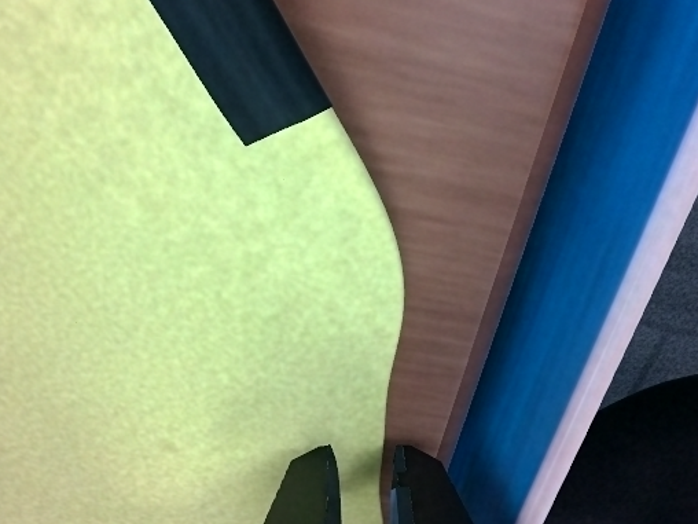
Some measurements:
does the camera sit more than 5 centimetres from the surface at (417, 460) yes
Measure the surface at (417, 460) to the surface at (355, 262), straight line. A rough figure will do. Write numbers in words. five centimetres
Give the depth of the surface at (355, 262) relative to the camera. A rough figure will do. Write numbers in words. ten centimetres
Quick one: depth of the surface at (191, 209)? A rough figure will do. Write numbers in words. nine centimetres
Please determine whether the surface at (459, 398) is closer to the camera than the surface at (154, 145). no
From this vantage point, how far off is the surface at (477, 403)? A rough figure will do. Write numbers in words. thirteen centimetres
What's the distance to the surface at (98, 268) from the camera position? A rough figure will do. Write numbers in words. ten centimetres
